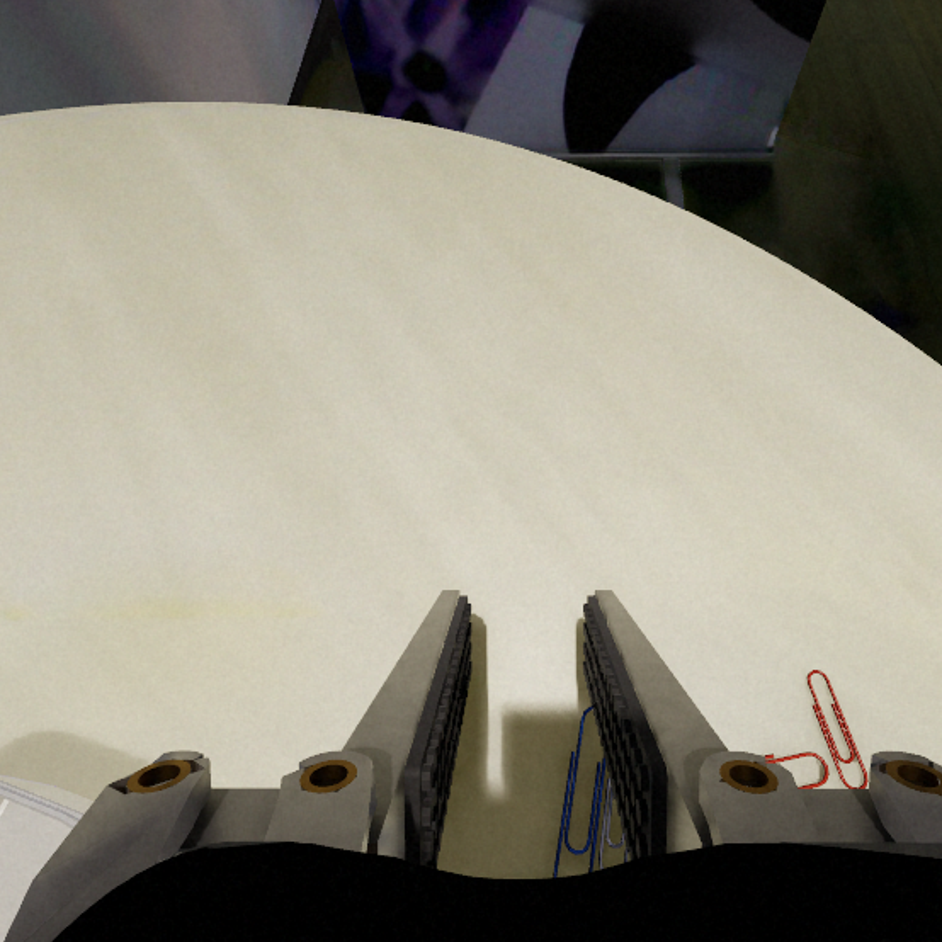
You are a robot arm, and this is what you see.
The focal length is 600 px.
Operator: Lateral offset, tool tip to the surface at (849, 760)? Measure in cm.
Robot: 9.0cm right
Operator: What forward distance along the gripper's pointing direction separates the fingertips from the surface at (849, 760)? Measure in cm.
Robot: 1.8cm
Operator: In the wrist-mounted camera's frame, is an up or a down shift needed to point at the surface at (849, 760)?
Robot: down
